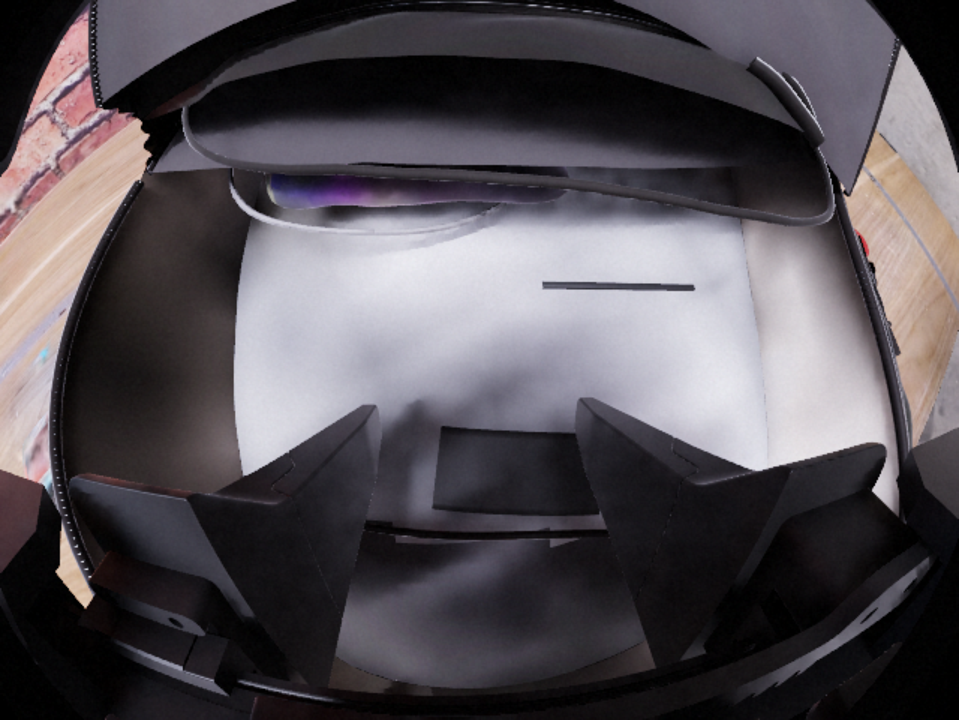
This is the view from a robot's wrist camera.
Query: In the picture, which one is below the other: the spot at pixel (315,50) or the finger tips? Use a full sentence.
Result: In the picture, the finger tips are below the spot at pixel (315,50).
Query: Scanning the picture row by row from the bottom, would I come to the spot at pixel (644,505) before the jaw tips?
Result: Yes.
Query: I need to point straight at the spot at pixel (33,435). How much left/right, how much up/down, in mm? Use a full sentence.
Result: Move 338 millimeters to the left and 59 millimeters down to align with the spot at pixel (33,435).
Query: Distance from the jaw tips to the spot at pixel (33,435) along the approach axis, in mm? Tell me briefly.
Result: The spot at pixel (33,435): 51 millimeters.
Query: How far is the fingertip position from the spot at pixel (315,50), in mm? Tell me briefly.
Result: It's 117 millimeters.
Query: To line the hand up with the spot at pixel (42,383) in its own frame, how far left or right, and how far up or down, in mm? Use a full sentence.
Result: The gripper should go 365 millimeters to the left and 34 millimeters down.
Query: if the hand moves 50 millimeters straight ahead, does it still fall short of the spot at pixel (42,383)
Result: yes
